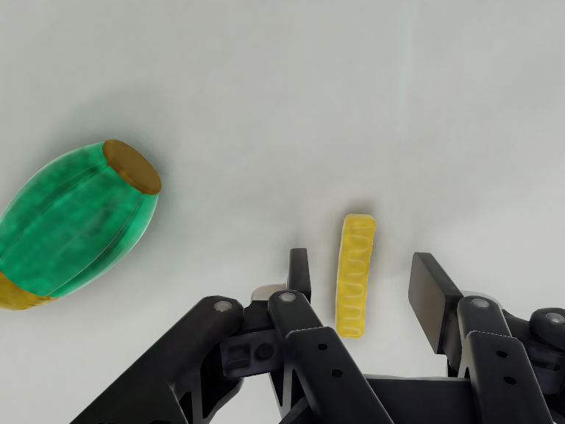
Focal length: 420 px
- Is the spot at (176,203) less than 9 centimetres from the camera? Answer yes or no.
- no
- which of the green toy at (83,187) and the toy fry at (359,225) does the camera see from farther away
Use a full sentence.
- Of the green toy at (83,187) and the toy fry at (359,225), the one farther from the camera is the toy fry.
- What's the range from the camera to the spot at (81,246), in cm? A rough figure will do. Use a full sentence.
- The spot at (81,246) has a depth from the camera of 14 centimetres.
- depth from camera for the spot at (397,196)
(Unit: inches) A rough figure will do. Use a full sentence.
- From where the picture was taken, the spot at (397,196) is about 7 inches away.
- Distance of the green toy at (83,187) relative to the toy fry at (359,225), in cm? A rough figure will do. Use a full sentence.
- The distance separating the toy fry at (359,225) and the green toy at (83,187) is roughly 10 centimetres.
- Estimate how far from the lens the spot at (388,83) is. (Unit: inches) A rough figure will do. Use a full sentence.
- The spot at (388,83) appears at a camera distance of 6 inches.
